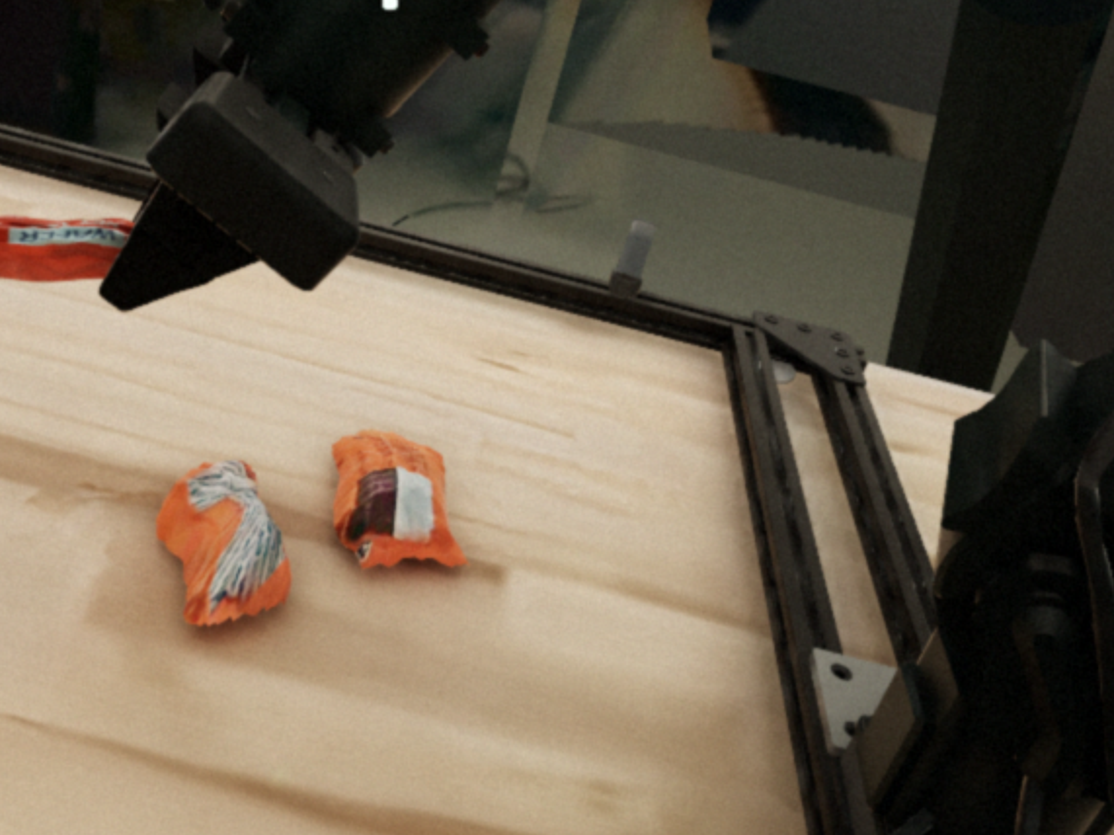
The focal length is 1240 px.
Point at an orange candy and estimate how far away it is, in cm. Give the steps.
Location: (207, 496)
Opposite edges: (177, 556), (274, 523)
Size in pixels = √((274 − 177)² + (556 − 523)²) = 102 px
True size ≈ 4.0 cm
Depth = focal length × true size / size in pixels = 1240 × 4.0 / 102 = 48.6 cm
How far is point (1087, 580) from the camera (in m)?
0.32
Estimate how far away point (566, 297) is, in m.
0.74
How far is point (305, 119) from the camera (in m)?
0.35
